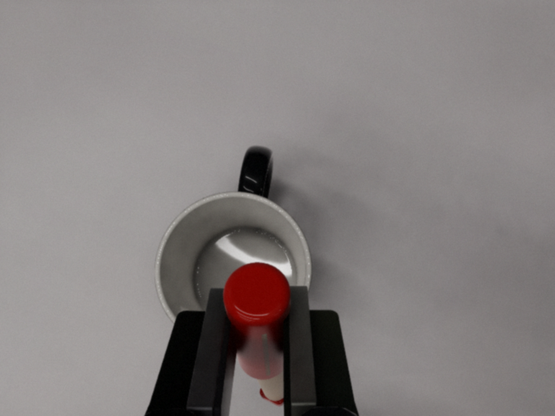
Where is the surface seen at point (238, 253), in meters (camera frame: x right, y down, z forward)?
(-0.028, 0.033, 0.334)

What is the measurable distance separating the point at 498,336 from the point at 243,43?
295 mm

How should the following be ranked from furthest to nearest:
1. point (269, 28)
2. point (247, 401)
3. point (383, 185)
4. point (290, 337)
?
point (269, 28), point (383, 185), point (247, 401), point (290, 337)

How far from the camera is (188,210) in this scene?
24.8 cm

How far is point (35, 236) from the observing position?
34.2cm

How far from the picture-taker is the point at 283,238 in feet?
1.034

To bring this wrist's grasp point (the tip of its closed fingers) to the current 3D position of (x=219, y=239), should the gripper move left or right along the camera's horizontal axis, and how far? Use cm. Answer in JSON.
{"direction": "left", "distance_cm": 3.8}

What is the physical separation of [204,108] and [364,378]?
0.767 ft

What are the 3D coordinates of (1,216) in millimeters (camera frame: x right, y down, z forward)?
(-206, 6, 345)

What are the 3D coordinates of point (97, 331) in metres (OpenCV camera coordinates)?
(-0.128, 0.088, 0.328)

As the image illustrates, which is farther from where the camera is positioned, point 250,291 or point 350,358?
point 350,358

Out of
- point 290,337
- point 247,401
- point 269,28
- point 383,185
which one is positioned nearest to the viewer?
point 290,337

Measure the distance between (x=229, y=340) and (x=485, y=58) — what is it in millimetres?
359

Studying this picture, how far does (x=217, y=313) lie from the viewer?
0.104 metres

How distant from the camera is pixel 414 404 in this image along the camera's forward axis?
1.045ft

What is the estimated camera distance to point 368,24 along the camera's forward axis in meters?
0.379

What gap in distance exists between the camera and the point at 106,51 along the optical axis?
373 millimetres

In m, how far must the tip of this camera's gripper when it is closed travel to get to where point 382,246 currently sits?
0.236

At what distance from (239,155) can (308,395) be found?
0.932ft

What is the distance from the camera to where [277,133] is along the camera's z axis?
1.177 feet

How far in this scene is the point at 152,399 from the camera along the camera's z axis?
0.286ft

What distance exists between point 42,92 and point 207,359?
0.346m

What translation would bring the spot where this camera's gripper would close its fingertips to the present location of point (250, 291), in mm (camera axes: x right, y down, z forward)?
(-1, -10, -21)

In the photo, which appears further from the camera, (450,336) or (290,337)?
(450,336)

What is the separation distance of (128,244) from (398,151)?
0.216m

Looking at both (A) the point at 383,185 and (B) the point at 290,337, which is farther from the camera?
(A) the point at 383,185

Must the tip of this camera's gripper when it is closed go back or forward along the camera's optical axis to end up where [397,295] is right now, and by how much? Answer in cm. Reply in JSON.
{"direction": "forward", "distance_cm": 21.4}
